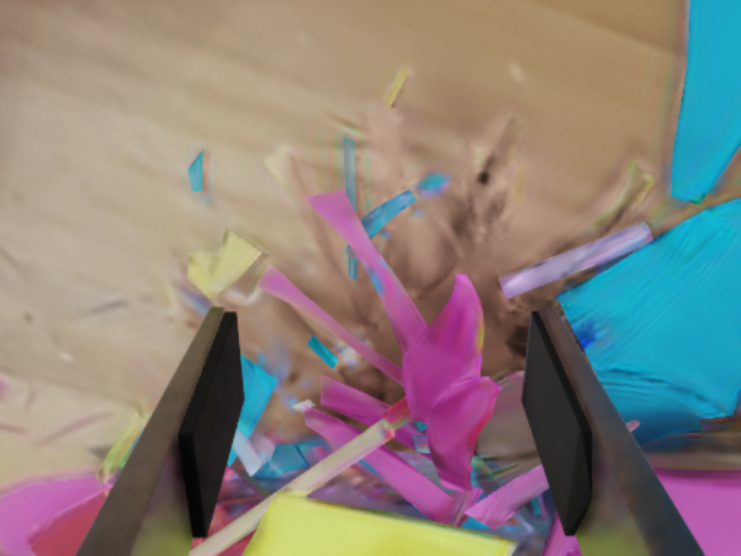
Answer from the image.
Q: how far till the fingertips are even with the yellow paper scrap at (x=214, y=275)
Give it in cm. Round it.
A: 1
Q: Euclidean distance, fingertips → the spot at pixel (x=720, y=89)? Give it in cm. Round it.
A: 11
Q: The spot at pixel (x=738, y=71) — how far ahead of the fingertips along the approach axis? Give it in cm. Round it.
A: 1
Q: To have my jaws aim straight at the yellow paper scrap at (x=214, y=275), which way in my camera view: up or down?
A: up
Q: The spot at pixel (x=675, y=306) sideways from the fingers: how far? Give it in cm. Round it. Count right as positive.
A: 8
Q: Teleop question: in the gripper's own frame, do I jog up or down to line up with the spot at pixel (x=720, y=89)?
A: up
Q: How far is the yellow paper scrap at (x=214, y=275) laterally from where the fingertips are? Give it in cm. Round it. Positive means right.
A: -5
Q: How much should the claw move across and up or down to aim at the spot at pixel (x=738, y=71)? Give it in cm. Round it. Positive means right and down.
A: [8, -7]
